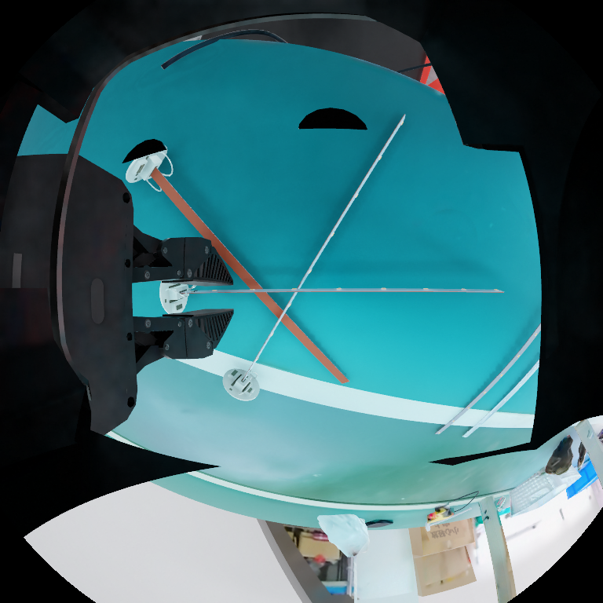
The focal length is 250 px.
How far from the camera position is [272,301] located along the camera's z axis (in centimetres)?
21.4

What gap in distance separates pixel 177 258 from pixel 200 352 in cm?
6.1

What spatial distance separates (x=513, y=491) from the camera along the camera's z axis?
0.508 metres

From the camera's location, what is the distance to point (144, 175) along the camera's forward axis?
15.7cm

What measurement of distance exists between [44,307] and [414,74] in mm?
706

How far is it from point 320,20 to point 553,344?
2.444 feet

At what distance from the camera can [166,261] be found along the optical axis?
0.378 ft

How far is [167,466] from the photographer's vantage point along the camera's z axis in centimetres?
1.3

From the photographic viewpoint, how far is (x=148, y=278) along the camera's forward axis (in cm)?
9.7

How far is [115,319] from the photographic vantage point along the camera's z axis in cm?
6.3

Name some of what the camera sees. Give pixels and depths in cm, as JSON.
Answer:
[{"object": "led strip", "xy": [173, 305], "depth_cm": 20.2}, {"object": "white plastic basket", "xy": [511, 492], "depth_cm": 51.2}]

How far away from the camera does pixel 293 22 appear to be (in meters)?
0.333

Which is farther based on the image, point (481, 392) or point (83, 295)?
point (481, 392)

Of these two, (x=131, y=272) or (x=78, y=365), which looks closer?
(x=78, y=365)

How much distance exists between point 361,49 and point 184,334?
2.227ft

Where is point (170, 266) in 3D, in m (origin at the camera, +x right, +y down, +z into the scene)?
(-0.068, -0.018, 0.119)

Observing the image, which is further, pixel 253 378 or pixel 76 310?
pixel 253 378

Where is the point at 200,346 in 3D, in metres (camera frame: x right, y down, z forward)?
(-0.064, 0.028, 0.148)
